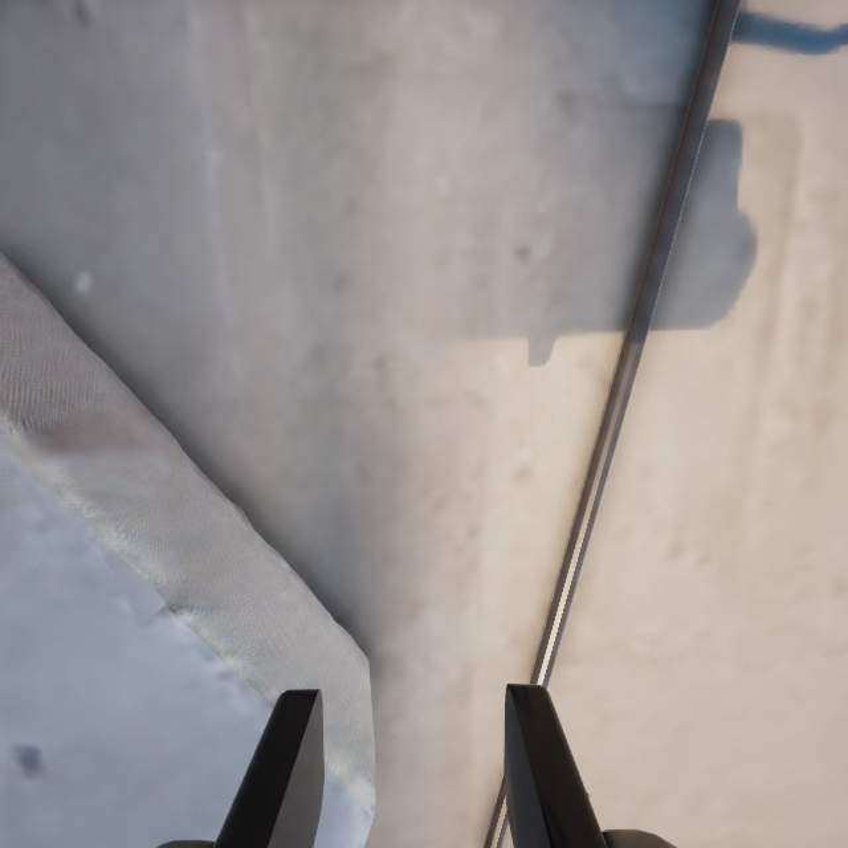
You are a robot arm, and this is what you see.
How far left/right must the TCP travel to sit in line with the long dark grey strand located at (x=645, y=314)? 80 mm to the right, more or less.
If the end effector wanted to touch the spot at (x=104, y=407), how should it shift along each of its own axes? It's 92 mm to the left, 50 mm up and 71 mm forward in the gripper's frame.
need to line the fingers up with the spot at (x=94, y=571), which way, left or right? Looks like left.
